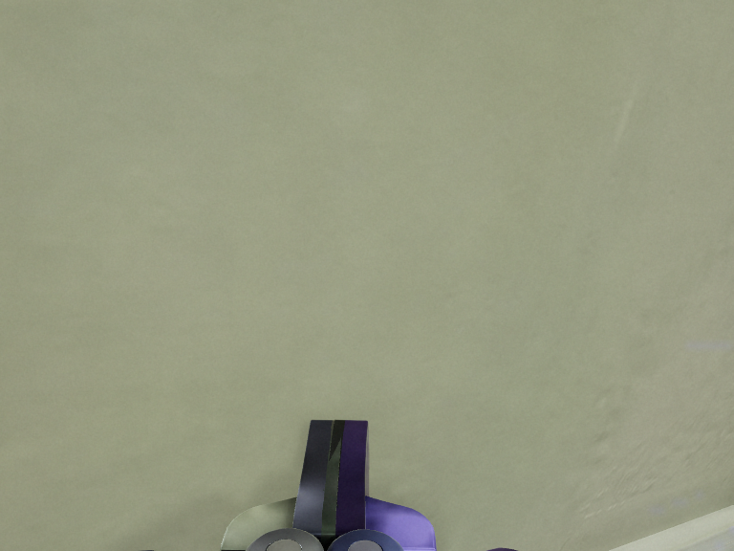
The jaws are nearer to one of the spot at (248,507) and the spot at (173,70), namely the spot at (248,507).
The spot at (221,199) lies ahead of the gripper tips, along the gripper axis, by 2.3 cm.
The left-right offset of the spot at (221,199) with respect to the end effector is 2.9 cm to the left.
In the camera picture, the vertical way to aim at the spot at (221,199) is up.
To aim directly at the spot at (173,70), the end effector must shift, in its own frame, up.
